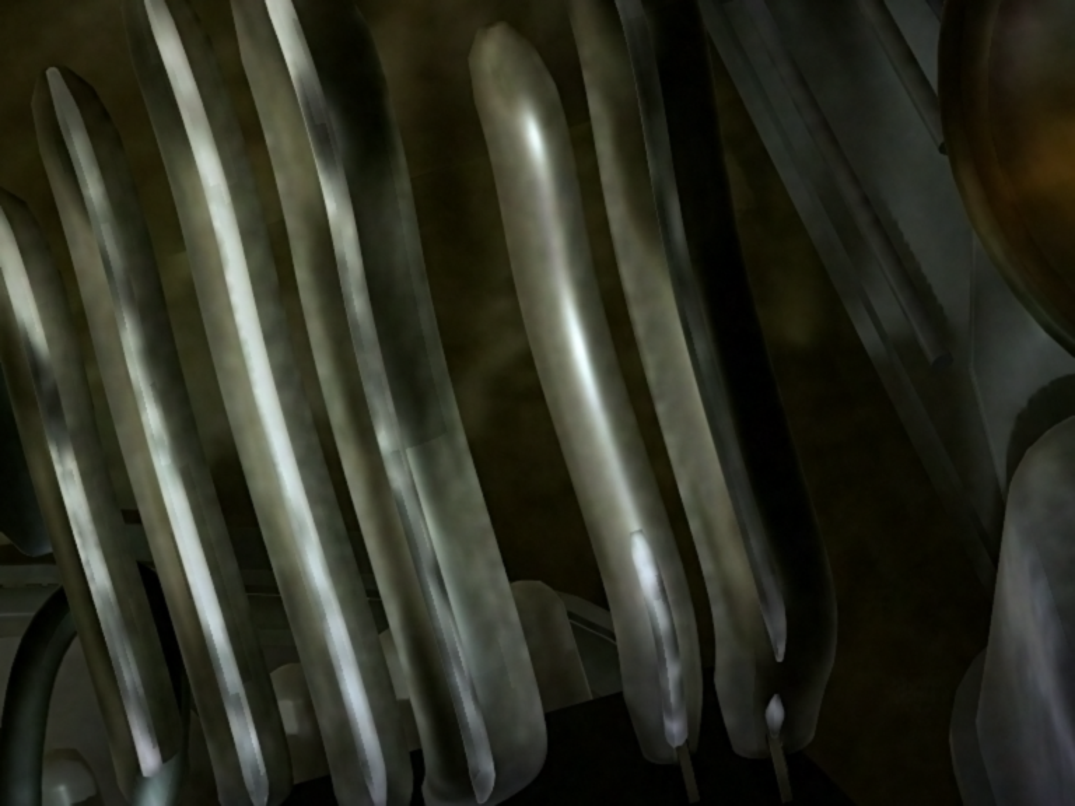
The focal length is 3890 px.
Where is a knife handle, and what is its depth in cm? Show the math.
Pixel: (370, 717)
Endpoints: (226, 413), (304, 392)
Size in the image = √((304 − 226)² + (413 − 392)²) = 81 px
Actual size ≈ 1.2 cm
Depth = focal length × actual size / size in the image = 3890 × 1.2 / 81 = 57.6 cm
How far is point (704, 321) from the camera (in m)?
0.53
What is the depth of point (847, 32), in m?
0.91
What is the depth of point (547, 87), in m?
0.55
